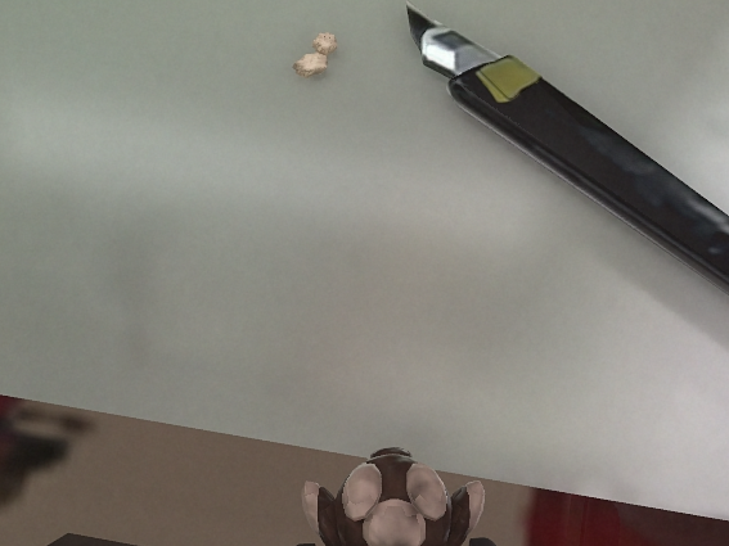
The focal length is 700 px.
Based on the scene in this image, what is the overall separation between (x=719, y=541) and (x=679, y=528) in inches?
2.10

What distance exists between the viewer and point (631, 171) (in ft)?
0.576

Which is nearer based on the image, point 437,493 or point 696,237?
point 437,493

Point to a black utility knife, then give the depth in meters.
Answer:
(706, 253), 0.173 meters

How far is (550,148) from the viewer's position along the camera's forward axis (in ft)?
0.578

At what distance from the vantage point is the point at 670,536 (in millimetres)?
578

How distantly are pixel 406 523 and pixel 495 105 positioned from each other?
11.8 centimetres

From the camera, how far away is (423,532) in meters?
0.092

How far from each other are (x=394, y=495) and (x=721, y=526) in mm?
518

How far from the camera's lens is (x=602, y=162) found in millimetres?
176

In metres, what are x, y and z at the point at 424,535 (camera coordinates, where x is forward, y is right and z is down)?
(0.092, 0.008, 0.034)

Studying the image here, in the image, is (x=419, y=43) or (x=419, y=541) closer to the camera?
(x=419, y=541)

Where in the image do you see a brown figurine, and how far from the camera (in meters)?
[391, 502], 0.092 meters

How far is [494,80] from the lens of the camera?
177 millimetres

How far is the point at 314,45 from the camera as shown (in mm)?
186

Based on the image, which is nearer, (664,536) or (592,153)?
(592,153)

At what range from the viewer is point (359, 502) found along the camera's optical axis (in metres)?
0.091

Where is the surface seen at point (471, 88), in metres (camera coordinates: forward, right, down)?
(0.178, 0.027, -0.047)
